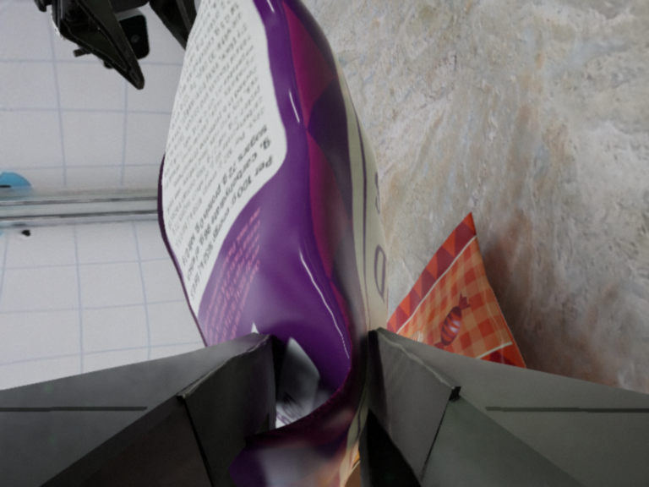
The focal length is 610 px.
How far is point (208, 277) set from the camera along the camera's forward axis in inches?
4.46

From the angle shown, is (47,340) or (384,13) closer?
(384,13)

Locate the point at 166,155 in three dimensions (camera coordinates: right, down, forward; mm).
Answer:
(-35, -20, 137)

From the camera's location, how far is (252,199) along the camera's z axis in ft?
0.32

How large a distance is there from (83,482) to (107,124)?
85.8 centimetres

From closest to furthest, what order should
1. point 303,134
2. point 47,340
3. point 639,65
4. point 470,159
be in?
1. point 303,134
2. point 639,65
3. point 470,159
4. point 47,340

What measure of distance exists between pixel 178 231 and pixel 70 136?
76.4 cm

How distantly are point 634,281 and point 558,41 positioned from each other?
94mm

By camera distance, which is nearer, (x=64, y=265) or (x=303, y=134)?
(x=303, y=134)

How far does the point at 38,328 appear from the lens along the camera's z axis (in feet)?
2.47

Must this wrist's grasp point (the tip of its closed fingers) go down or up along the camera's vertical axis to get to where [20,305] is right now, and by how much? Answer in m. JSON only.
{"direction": "down", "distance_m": 0.058}

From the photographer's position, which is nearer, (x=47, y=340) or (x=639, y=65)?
(x=639, y=65)

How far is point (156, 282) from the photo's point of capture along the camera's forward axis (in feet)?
2.76

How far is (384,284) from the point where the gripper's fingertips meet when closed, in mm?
18

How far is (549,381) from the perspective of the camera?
0.149 feet

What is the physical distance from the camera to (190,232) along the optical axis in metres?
0.12

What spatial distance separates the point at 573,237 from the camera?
0.755 feet

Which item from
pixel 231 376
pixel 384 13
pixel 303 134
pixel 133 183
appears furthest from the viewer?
pixel 133 183

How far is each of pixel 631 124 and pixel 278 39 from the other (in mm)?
148

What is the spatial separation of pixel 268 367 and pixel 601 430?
0.05 m

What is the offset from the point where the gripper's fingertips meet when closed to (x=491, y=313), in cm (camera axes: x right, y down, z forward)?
(6.8, 0.8, 14.9)

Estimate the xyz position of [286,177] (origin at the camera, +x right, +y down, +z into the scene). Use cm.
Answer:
(-0.5, -1.0, 8.9)

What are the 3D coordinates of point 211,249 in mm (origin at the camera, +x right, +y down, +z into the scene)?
(-20, 1, 111)

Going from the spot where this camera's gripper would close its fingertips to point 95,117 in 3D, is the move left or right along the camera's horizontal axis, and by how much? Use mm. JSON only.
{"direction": "left", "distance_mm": 301}

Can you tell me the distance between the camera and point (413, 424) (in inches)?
2.03

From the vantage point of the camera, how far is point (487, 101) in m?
0.27

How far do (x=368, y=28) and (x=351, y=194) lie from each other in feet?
1.02
